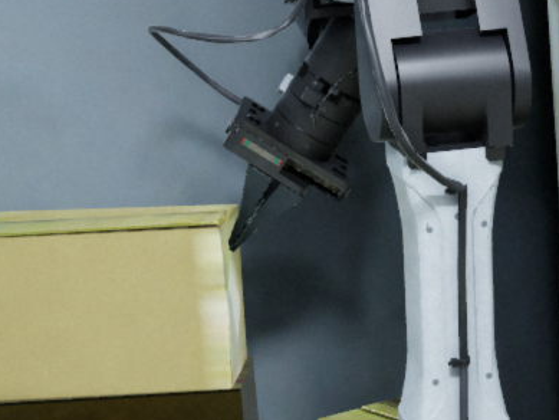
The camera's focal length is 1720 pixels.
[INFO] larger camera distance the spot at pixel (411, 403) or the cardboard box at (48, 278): The cardboard box at (48, 278).
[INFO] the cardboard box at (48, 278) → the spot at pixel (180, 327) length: 0.11 m.
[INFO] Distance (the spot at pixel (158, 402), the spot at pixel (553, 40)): 0.44 m.
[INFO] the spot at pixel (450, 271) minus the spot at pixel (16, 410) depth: -0.29 m.
